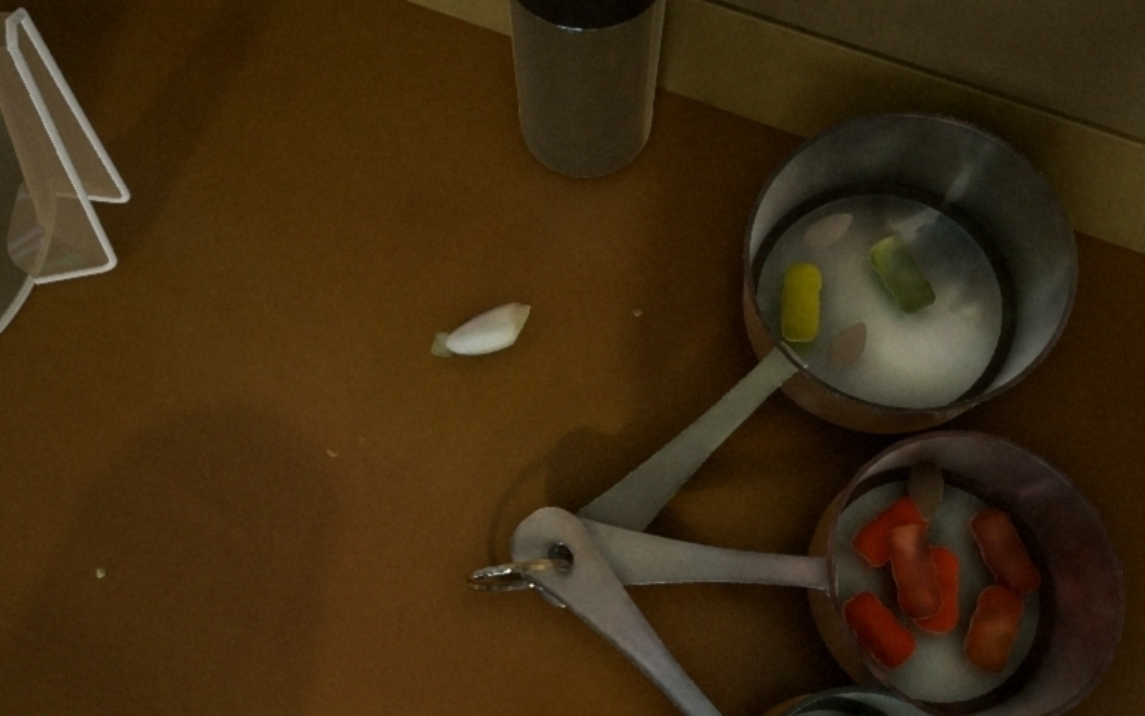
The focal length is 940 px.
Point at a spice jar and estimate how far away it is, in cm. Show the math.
Location: (598, 78)
Edges: (517, 88), (654, 88)
Span in pixels = 654 - 517 = 137 px
True span ≈ 4.0 cm
Depth = focal length * true span / span in pixels = 940 * 4.0 / 137 = 27.4 cm
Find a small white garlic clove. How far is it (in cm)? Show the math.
Location: (485, 331)
Edges: (435, 353), (527, 316)
Span in pixels = sqrt((527 - 435)^2 + (353 - 316)^2) = 99 px
True span ≈ 3.0 cm
Depth = focal length * true span / span in pixels = 940 * 3.0 / 99 = 28.5 cm
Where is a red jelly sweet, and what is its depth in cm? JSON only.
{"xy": [889, 639], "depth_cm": 24.5}
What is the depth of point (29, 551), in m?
0.26
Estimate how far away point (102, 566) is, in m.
0.26
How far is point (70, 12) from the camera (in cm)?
32.8
